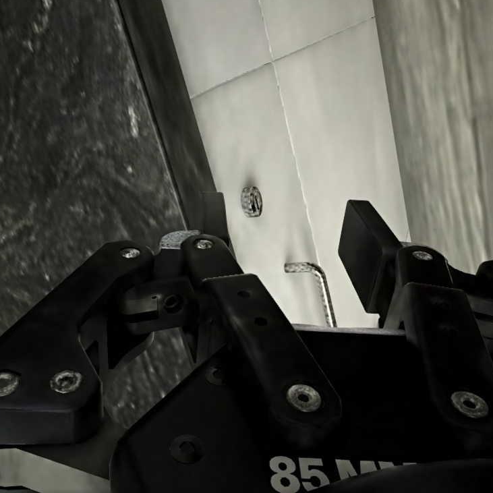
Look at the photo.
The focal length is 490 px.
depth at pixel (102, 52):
227 millimeters.
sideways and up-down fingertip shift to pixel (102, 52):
Left: 74 millimeters / up: 47 millimeters.
